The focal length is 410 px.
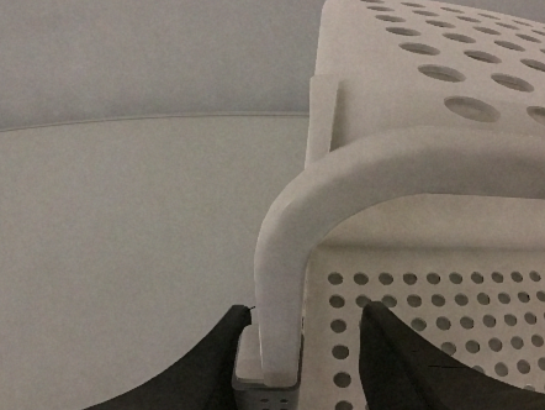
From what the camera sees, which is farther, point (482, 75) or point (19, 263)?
point (19, 263)

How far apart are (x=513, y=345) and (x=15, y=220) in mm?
361

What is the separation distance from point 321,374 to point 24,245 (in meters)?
0.227

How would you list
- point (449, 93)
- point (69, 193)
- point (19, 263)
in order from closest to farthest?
point (449, 93) < point (19, 263) < point (69, 193)

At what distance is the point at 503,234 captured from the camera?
9.30 inches

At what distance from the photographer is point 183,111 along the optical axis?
35.9cm

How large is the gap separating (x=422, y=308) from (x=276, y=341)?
0.594 ft

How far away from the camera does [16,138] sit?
358 millimetres

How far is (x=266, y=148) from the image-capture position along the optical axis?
324 millimetres

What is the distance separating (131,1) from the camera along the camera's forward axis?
0.283 m

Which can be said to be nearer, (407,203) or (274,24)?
(407,203)

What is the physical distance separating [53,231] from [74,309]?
0.074 m

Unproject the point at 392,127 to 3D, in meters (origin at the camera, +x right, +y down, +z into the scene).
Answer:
(0.015, -0.010, 0.050)

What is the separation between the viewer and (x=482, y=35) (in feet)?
0.317

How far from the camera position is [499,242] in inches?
9.52

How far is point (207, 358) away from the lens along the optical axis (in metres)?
0.080

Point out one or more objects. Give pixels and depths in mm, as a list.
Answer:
- white basket (534, 122): 53 mm

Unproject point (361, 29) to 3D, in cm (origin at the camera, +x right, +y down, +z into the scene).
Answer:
(2.1, -4.4, 9.2)
